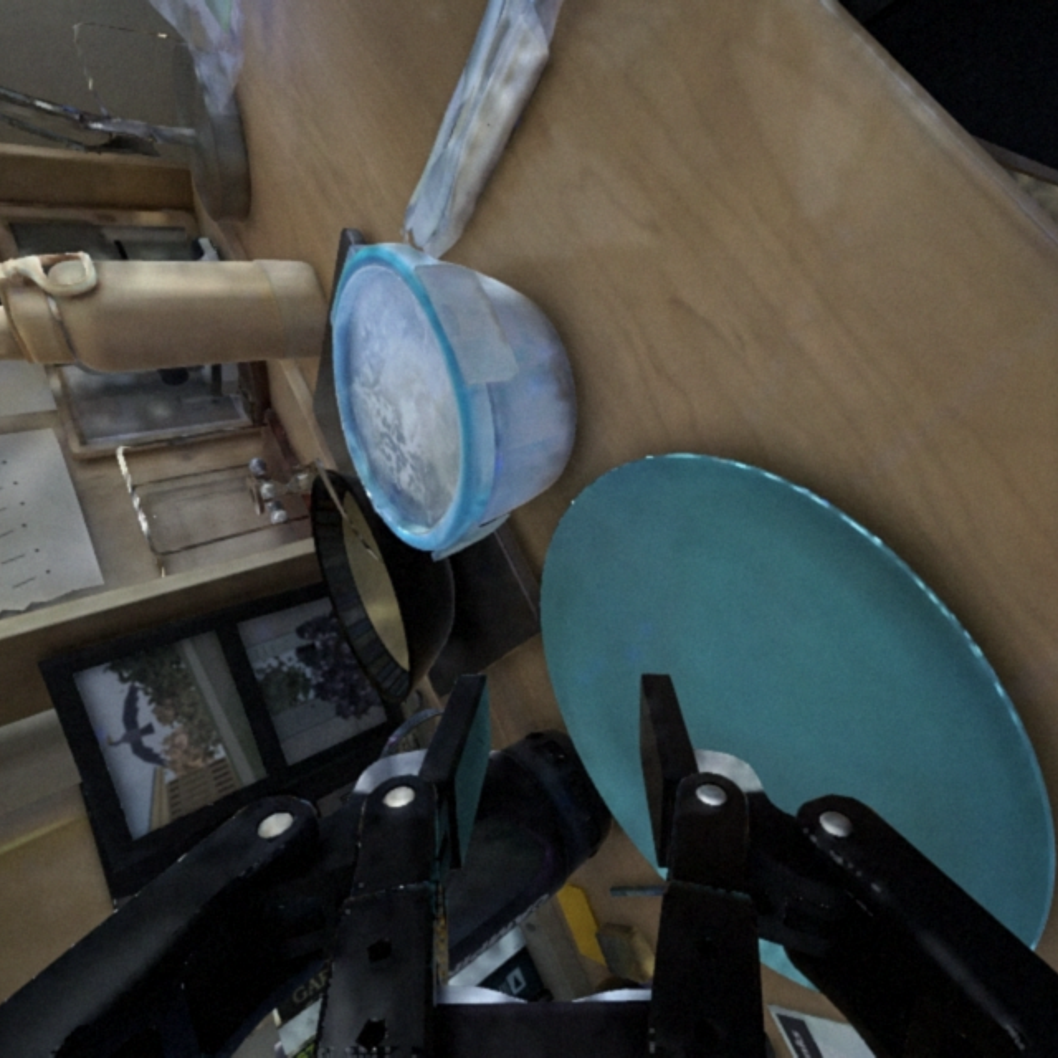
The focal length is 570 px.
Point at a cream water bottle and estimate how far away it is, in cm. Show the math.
Location: (230, 319)
Opposite edges: (185, 261), (186, 366)
Size in pixels = sqrt((186 - 185)^2 + (366 - 261)^2) = 105 px
Physical size ≈ 9.2 cm
Distance from the camera = focal length * physical size / size in pixels = 570 * 9.2 / 105 = 49.9 cm
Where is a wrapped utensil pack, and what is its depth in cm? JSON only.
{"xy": [445, 185], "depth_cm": 34.0}
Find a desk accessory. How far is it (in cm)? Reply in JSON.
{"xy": [275, 457], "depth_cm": 78.8}
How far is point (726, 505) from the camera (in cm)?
24.3
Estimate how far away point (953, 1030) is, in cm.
7.2
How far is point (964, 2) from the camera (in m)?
0.715
